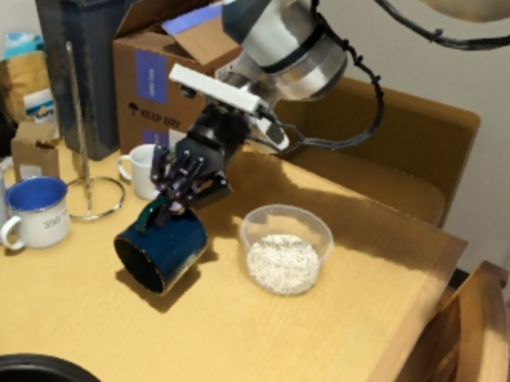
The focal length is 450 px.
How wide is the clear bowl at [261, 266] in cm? Around 13 centimetres
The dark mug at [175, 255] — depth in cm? Around 58 centimetres
